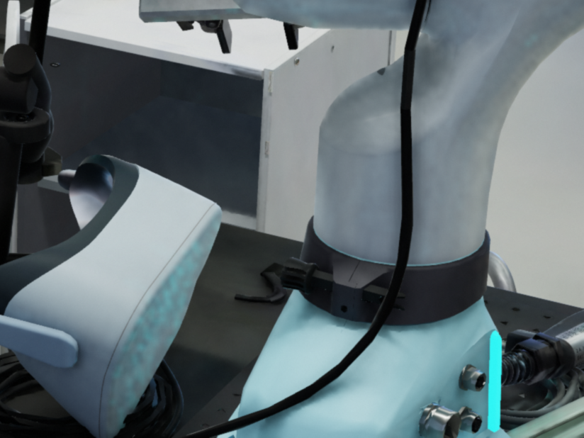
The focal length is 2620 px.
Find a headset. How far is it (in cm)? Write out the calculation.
Pixel: (110, 310)
Edge pixels: (29, 373), (176, 183)
Apparent size = √((176 − 29)² + (373 − 183)²) = 240 px
True size ≈ 17.3 cm
Distance from the camera = focal length × true size ÷ apparent size = 2620 × 17.3 ÷ 240 = 188.9 cm
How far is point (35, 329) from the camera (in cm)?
173.1
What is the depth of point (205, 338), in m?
1.956
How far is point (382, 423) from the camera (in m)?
1.603
